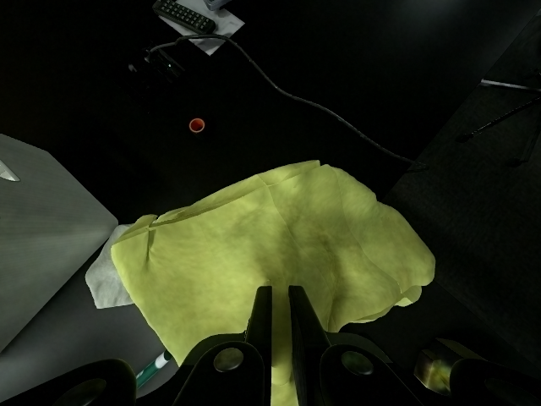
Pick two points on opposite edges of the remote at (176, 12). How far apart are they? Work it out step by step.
Physical size ≈ 16.9 cm
Endpoints: (155, 2), (213, 31)
Size in pixels = √((213 − 155)² + (31 − 2)²) = 65 px
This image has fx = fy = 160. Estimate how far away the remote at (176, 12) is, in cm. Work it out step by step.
Distance = focal length × physical size ÷ size in pixels = 160 × 16.9 ÷ 65 = 41.6 cm
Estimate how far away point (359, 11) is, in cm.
42.5
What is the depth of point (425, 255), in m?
0.106
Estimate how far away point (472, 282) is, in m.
1.008
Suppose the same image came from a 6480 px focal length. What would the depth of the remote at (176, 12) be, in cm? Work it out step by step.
Distance = focal length × physical size ÷ size in pixels = 6480 × 16.9 ÷ 65 = 1684.8 cm
